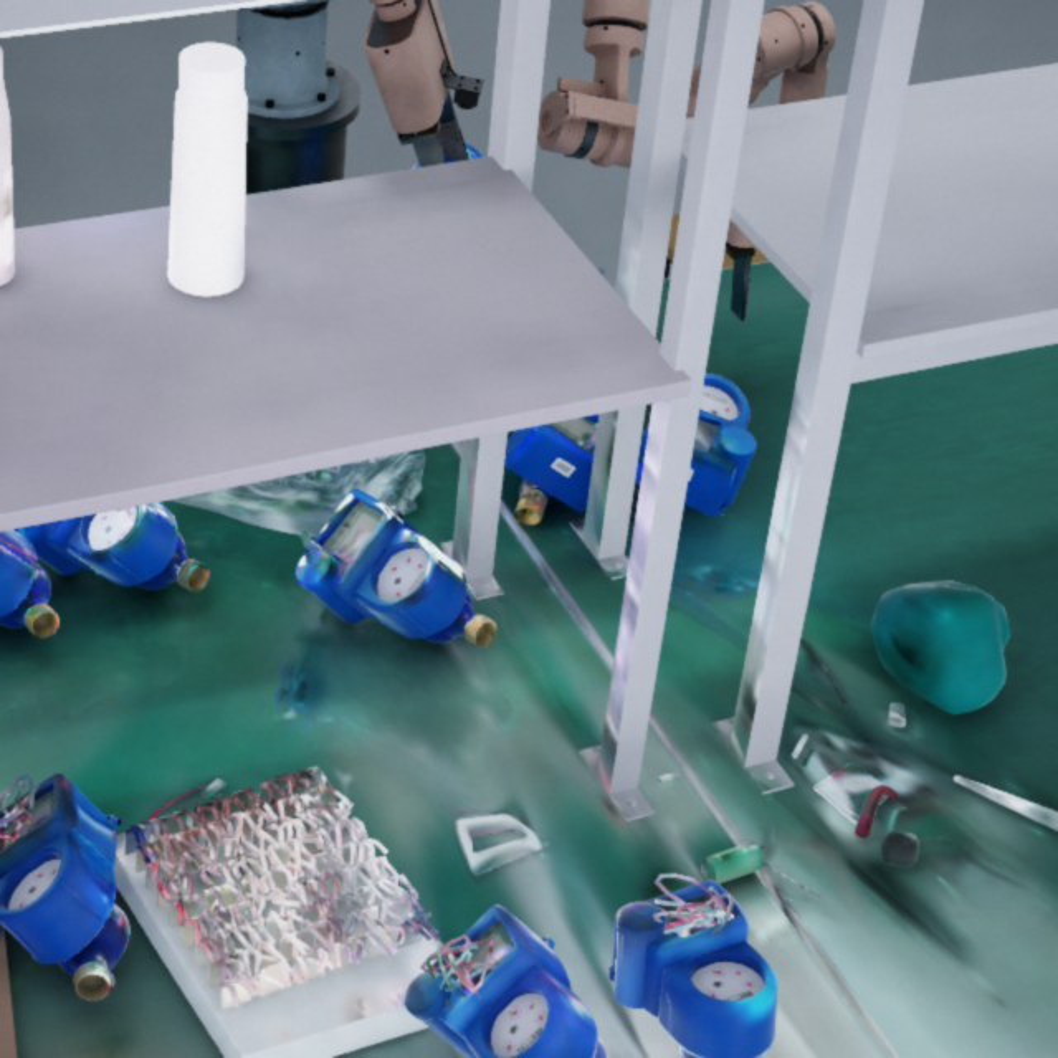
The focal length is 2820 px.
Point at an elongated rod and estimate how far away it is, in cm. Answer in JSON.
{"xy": [1027, 810], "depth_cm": 261.4}
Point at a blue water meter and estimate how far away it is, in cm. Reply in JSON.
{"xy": [351, 581], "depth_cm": 268.8}
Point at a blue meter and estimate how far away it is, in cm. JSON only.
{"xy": [733, 994], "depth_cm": 227.3}
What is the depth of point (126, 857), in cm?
242.5
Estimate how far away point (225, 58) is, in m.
2.232
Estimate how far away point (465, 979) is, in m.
2.260
